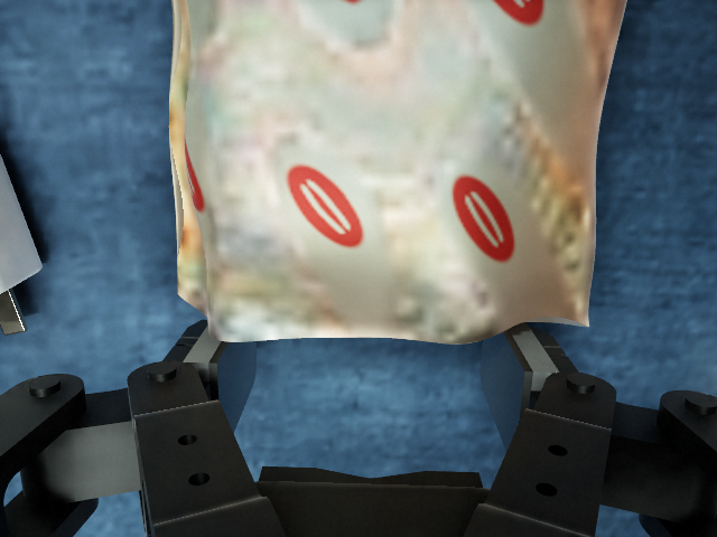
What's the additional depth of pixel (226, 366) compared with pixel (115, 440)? Around 21 millimetres.
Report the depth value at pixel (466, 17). Around 101 millimetres.
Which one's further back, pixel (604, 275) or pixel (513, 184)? Pixel (604, 275).
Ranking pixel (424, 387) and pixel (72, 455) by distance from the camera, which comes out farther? Pixel (424, 387).
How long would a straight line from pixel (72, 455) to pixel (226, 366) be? Around 33 millimetres.
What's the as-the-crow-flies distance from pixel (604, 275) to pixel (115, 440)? Around 122 millimetres.
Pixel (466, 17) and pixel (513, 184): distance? Around 30 millimetres.
